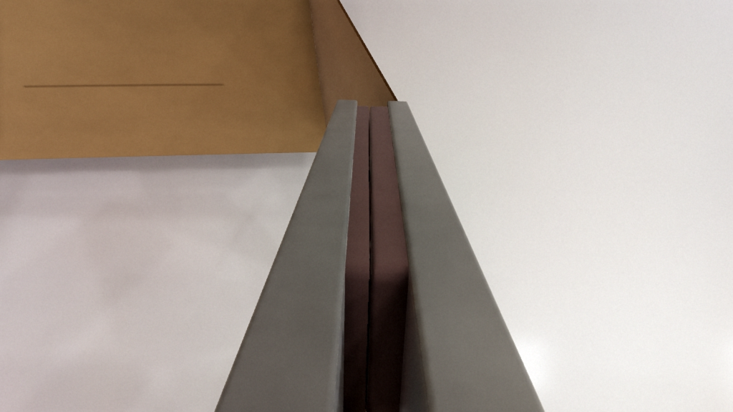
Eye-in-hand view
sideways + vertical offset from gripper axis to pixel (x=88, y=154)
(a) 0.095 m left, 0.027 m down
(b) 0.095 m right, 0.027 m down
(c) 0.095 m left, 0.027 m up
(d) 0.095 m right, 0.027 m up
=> (a)
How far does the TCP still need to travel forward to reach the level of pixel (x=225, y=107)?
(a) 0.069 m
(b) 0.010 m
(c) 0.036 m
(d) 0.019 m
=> (a)
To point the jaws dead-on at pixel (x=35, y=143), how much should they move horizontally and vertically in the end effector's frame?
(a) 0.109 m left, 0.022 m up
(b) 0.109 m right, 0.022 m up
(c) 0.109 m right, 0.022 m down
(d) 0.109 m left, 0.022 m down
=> (d)
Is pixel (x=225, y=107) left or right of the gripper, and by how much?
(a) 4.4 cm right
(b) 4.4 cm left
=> (b)
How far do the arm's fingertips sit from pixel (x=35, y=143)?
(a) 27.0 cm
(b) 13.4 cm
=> (b)
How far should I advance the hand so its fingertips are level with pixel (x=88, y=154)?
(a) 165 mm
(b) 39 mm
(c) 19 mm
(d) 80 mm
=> (d)
